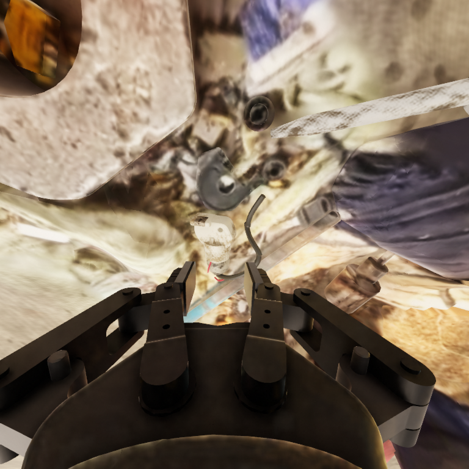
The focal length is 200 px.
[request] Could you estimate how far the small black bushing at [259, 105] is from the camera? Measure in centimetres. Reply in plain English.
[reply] The estimated depth of the small black bushing at [259, 105] from the camera is 16.4 centimetres.
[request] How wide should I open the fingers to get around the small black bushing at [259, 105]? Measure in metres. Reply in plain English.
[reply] Width-wise, the small black bushing at [259, 105] comes in at 0.024 metres.
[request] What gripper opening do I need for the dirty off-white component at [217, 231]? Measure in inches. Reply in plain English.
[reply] To fit around the dirty off-white component at [217, 231], the fingers should spread 1.6 inches.
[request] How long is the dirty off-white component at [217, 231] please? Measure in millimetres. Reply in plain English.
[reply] The estimated length of the dirty off-white component at [217, 231] is 58 millimetres.
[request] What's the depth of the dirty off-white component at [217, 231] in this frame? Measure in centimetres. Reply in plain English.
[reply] Along the camera's viewing axis, the dirty off-white component at [217, 231] is 21.4 centimetres out.
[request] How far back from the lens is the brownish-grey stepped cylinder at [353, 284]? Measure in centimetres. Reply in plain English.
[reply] Looking through the camera, the brownish-grey stepped cylinder at [353, 284] is about 23.8 centimetres away.
